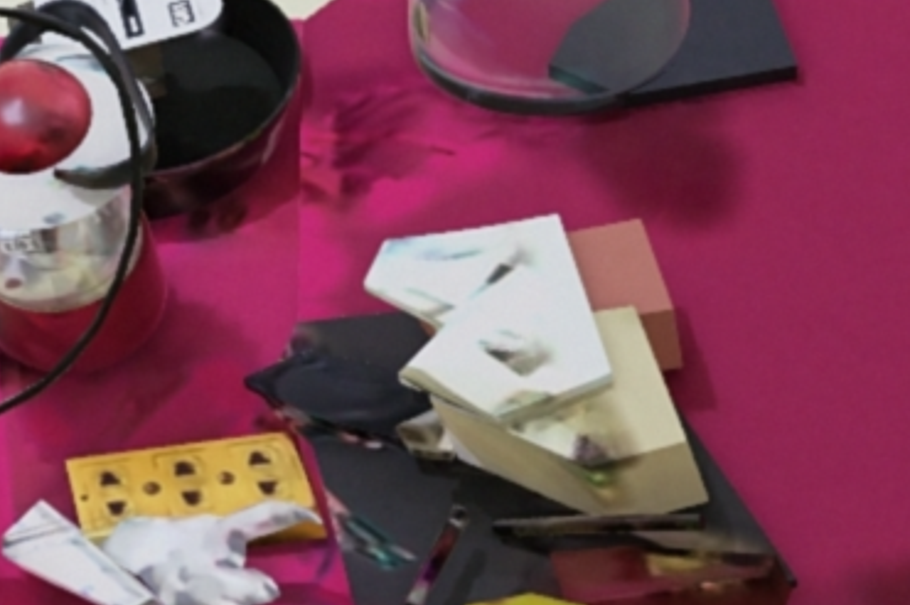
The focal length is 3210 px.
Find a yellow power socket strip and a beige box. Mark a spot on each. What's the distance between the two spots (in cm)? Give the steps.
Yellow power socket strip: pixel (151, 473), depth ~ 179.3 cm
Beige box: pixel (532, 399), depth ~ 171.3 cm
Offset in the image plane ~ 21.7 cm
Depth offset = 179.3 - 171.3 = 8.0 cm
Distance = sqrt(offset in the image plane**2 + depth offset**2) = sqrt(21.7**2 + 8.0**2) = 23.1 cm
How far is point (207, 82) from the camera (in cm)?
202.8
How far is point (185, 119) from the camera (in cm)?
200.7
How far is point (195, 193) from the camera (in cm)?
194.6
